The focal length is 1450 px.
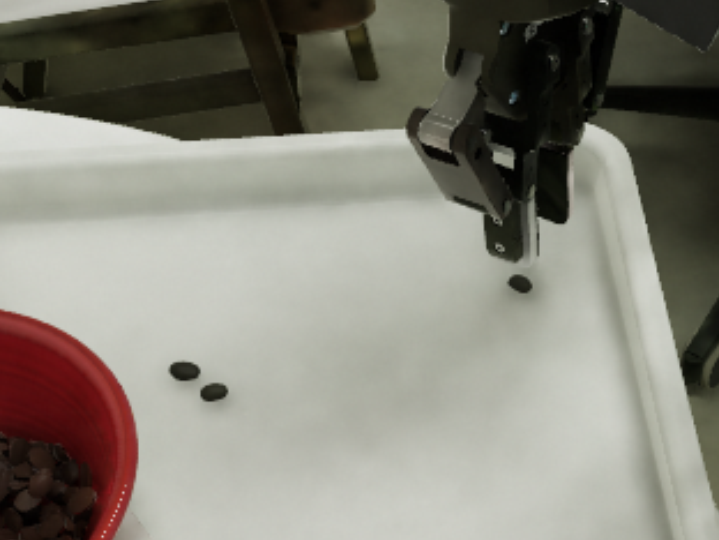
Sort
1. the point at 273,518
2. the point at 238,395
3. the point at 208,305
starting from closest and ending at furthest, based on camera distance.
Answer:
the point at 273,518 → the point at 238,395 → the point at 208,305

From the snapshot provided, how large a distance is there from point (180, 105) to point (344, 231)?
0.772 m

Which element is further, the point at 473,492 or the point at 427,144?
the point at 473,492

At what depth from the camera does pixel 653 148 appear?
1.846 meters

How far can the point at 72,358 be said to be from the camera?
1.749 feet

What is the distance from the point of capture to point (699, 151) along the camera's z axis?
6.028ft

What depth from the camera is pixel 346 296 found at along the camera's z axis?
0.632 meters

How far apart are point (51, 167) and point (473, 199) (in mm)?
225

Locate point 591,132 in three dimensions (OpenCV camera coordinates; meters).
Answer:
(0.106, -0.063, 0.662)

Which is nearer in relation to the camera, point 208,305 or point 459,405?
point 459,405

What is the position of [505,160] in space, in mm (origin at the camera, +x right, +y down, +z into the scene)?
(68, -51, 670)

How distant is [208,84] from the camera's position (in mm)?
1388

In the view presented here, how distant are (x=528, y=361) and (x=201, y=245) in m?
0.162

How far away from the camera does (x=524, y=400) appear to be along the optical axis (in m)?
0.582

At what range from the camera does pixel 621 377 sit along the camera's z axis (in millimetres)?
587

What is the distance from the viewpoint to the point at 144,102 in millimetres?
1405

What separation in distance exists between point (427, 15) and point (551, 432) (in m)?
1.590

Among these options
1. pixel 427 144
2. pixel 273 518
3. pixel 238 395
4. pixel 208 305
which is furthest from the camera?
pixel 208 305

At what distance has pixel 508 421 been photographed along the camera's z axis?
0.574 m

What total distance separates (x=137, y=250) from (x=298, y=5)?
722 millimetres

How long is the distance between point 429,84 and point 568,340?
4.593ft

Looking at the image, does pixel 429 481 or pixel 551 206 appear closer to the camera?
pixel 429 481

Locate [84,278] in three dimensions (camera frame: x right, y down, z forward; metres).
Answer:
(-0.120, 0.004, 0.652)
